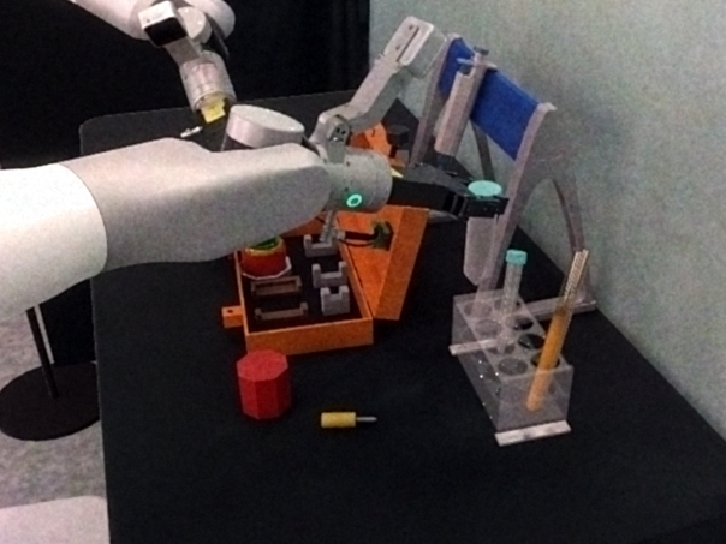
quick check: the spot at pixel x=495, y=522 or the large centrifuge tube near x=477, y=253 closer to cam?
That would be the spot at pixel x=495, y=522.

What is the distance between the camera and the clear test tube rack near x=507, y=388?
The camera is 807 mm from the clear test tube rack near x=507, y=388.

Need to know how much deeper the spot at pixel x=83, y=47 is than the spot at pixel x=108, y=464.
I'd say 972 mm.

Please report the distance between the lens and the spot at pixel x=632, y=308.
Its depth is about 989 mm.

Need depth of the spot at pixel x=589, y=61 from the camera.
About 988 mm from the camera.

